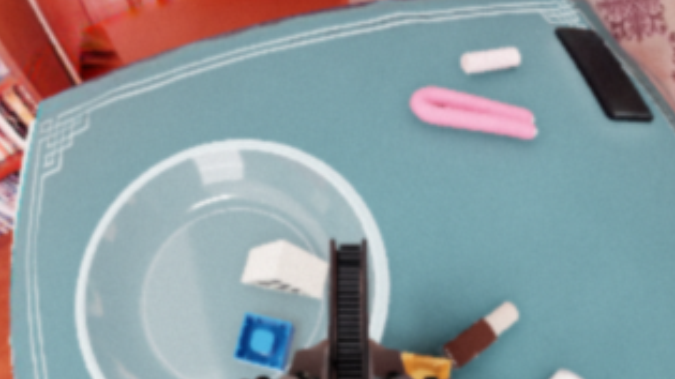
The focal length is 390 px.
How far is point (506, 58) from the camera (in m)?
0.370
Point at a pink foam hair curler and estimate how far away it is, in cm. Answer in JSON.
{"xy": [496, 118], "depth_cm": 33.4}
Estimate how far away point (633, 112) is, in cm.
36.0
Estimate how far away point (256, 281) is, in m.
0.272
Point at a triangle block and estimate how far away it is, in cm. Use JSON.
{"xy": [294, 277], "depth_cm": 26.5}
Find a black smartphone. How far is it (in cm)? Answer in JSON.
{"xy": [588, 52], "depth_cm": 40.1}
